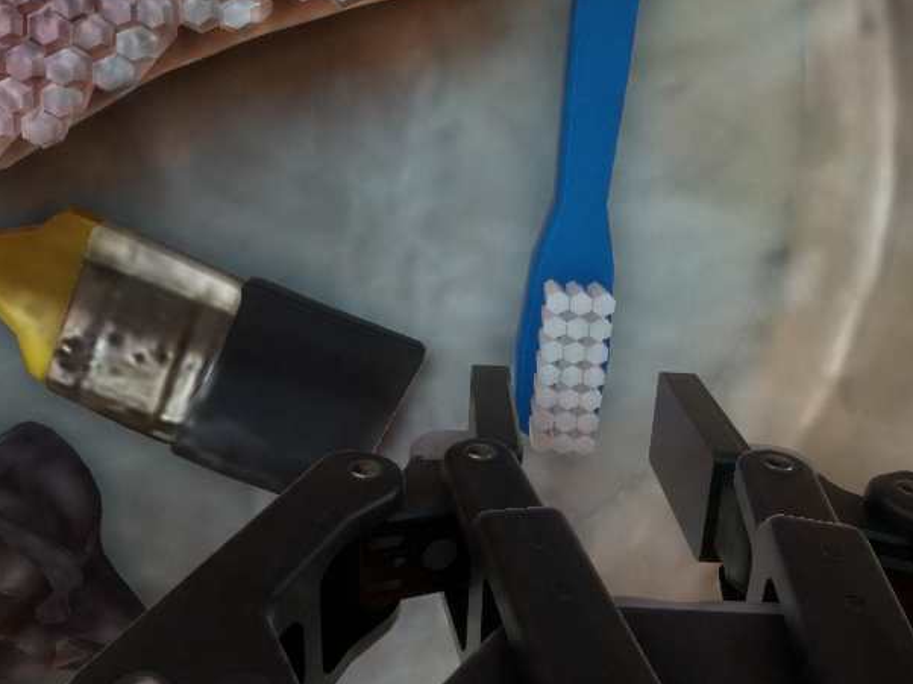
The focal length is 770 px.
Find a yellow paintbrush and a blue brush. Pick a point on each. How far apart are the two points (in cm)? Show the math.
Yellow paintbrush: at (94, 310), depth ≈ 19.7 cm
Blue brush: at (596, 81), depth ≈ 18.0 cm
Difference across the image ≈ 13.6 cm
Depth difference = 19.7 − 18.0 = 1.7 cm
Distance = √(difference across the image² + depth difference²) = √(13.6² + 1.7²) = 13.7 cm
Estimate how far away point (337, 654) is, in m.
0.114
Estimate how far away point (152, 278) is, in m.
0.195
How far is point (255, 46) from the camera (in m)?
0.187
